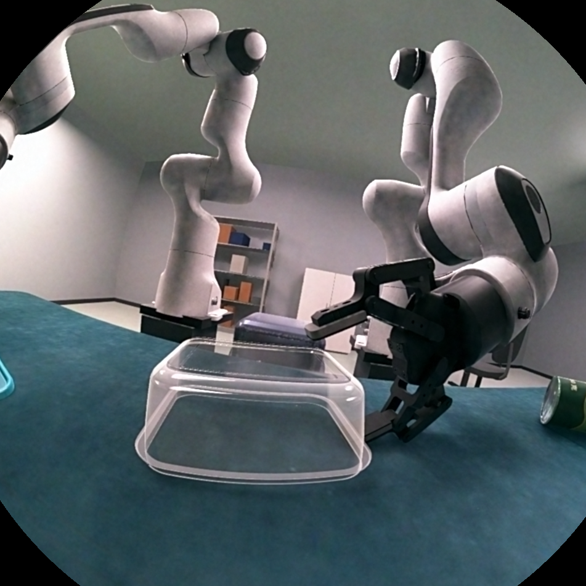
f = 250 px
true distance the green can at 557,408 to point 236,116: 0.76 meters
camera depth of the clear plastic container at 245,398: 0.11 meters
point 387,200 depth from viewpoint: 0.46 meters
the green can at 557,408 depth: 0.15 meters
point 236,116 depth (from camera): 0.46 meters
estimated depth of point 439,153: 0.28 meters
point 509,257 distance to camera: 0.18 meters
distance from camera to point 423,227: 0.29 meters
